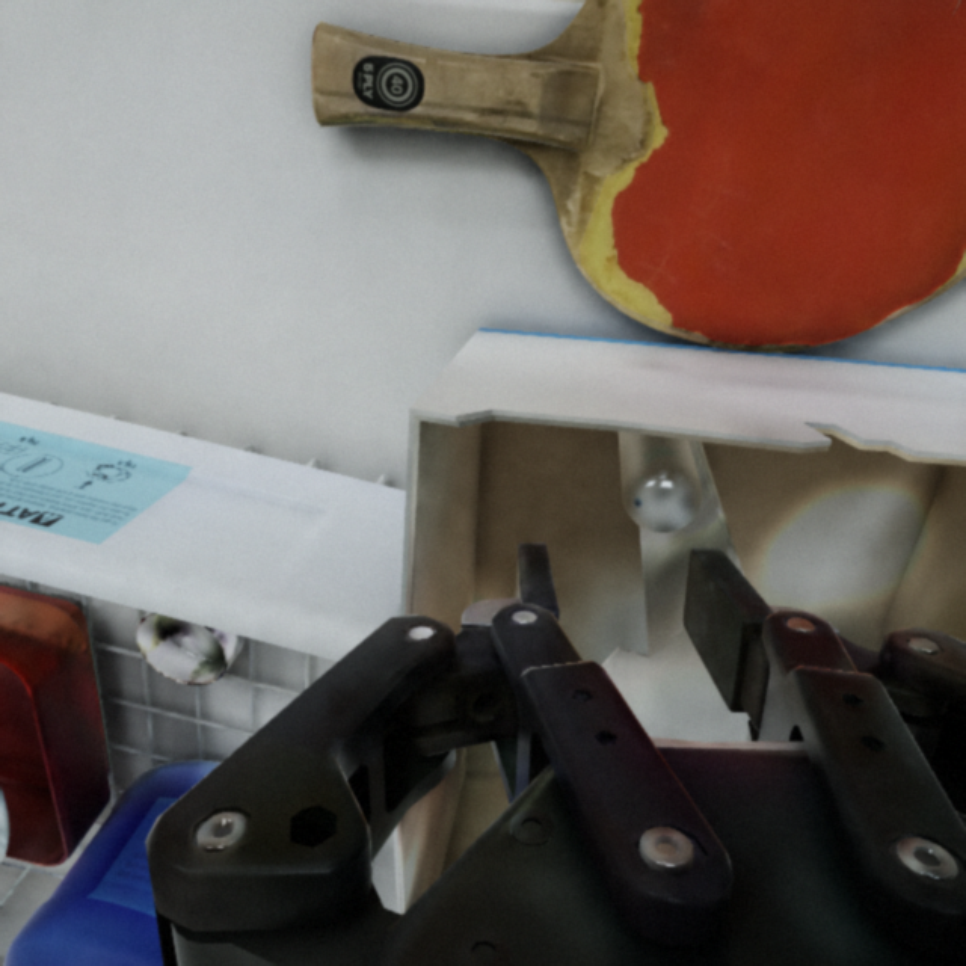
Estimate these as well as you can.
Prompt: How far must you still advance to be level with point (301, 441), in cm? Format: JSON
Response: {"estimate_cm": 17.1}

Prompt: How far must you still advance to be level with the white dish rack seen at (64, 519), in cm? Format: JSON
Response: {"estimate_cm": 6.5}

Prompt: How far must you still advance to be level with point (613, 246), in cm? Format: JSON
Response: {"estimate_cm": 12.3}

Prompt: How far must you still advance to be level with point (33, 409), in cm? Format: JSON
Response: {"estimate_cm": 13.9}

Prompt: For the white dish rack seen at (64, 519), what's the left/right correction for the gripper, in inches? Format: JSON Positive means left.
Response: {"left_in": 7.1}

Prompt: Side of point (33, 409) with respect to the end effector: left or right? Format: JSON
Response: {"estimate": "left"}

